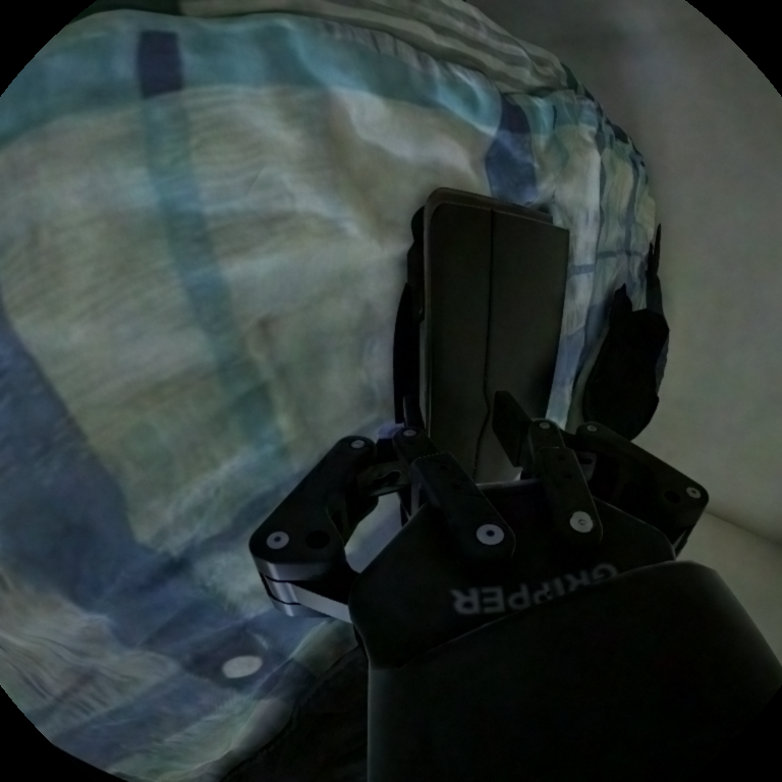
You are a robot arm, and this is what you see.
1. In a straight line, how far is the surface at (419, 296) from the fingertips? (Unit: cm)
6.0 cm
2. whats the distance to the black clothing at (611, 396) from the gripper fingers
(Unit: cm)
42.1 cm
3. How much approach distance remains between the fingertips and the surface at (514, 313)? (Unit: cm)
8.4 cm
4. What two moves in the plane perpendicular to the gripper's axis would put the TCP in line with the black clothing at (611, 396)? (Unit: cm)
right: 31.3 cm; down: 10.5 cm
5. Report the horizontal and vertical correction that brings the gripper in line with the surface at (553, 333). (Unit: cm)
right: 13.1 cm; up: 0.9 cm
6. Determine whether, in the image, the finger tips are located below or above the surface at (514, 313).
below
